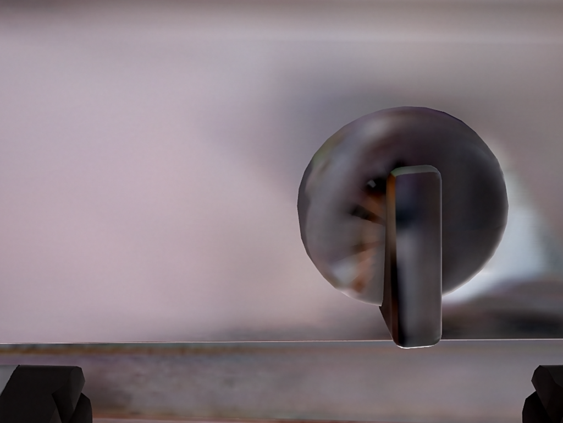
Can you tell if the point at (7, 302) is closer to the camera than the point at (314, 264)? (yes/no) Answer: No
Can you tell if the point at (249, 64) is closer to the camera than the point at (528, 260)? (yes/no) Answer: Yes
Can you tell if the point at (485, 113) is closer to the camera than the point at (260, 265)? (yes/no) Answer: Yes
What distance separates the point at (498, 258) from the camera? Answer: 15.0 cm
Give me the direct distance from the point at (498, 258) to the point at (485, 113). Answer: 4.3 cm
